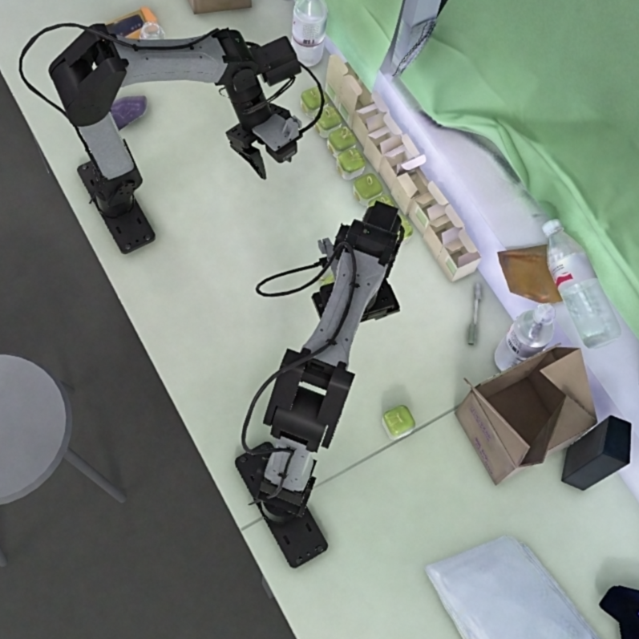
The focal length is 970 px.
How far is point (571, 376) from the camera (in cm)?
149.3
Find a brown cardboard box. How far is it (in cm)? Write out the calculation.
Location: (523, 419)
Edge pixels: (510, 367), (552, 454)
Size in pixels = sqrt((552 - 510)^2 + (454 - 367)^2) = 97 px
Real size ≈ 16.1 cm
Distance from the camera = focal length * real size / size in pixels = 970 * 16.1 / 97 = 161.0 cm
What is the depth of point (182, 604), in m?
2.205
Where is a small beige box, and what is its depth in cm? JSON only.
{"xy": [374, 115], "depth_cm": 186.9}
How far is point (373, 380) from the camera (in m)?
1.673
